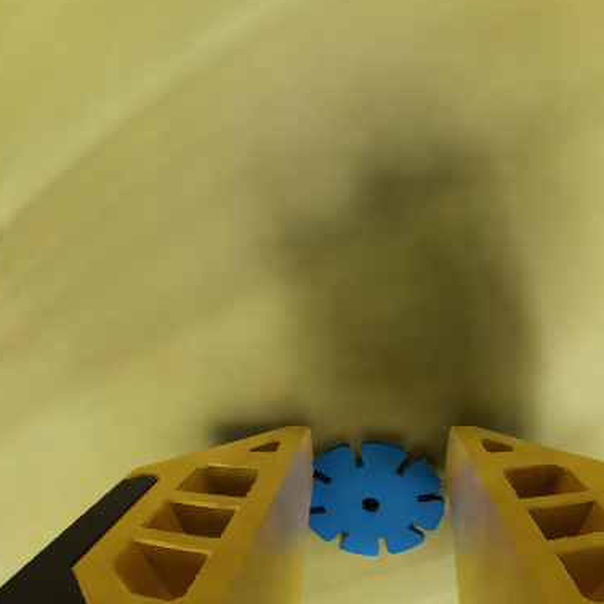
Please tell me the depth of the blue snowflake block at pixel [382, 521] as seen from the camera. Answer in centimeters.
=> Roughly 9.5 centimeters.
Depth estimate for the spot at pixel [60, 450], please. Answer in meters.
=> Maybe 0.111 meters.
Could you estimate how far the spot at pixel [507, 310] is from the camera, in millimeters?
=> The camera is 81 millimeters from the spot at pixel [507, 310].
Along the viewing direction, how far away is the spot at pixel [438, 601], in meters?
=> Maybe 0.104 meters.
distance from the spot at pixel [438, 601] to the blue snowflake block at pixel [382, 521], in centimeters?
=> Close to 3.9 centimeters.
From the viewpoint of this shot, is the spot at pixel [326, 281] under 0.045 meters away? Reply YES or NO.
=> NO
